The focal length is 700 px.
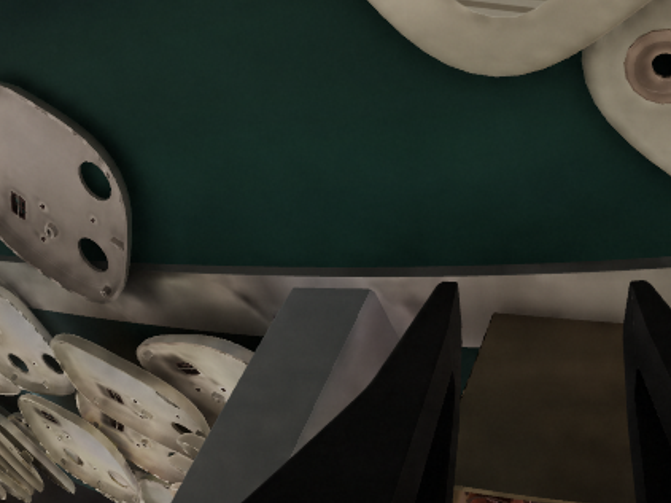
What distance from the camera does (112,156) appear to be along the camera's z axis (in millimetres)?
295

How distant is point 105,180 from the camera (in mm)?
309

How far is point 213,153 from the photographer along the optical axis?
263mm

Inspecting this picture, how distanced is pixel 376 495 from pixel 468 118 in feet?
0.507

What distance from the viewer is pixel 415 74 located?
20.0cm

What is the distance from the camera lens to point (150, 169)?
0.288 m

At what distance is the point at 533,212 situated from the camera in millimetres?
217

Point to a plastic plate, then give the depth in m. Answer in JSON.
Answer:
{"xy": [145, 405], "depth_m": 0.416}

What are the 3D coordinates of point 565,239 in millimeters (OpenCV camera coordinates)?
(75, -3, 220)

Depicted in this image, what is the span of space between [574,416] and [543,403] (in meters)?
0.011

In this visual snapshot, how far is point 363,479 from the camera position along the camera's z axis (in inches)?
2.75

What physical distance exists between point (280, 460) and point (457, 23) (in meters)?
0.145

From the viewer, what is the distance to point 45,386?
0.495 metres

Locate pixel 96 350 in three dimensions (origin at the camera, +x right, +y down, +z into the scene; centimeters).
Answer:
(-13.1, 5.6, 36.5)
